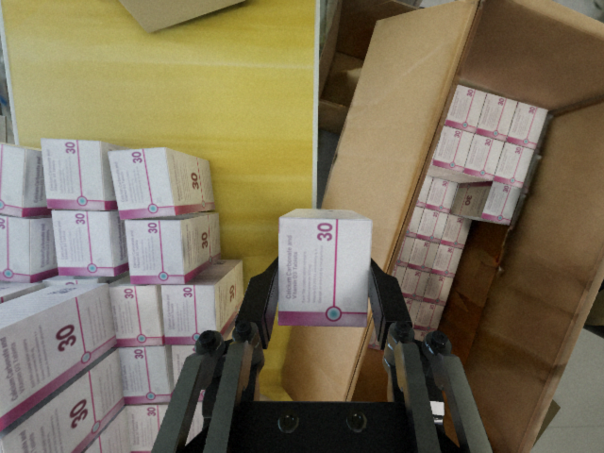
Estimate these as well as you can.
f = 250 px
sensor-to-spot at pixel (401, 176) distance (mm): 254
the medicine box near (336, 244) observed depth (mm): 136
distance from camera to the spot at pixel (167, 194) (mm): 245
depth at the spot at pixel (98, 450) (mm): 242
sensor-to-spot at pixel (296, 450) distance (mm): 68
which farther the spot at pixel (103, 13) vs the spot at pixel (253, 434): spot at pixel (103, 13)
measured depth of the spot at pixel (262, 178) (mm): 331
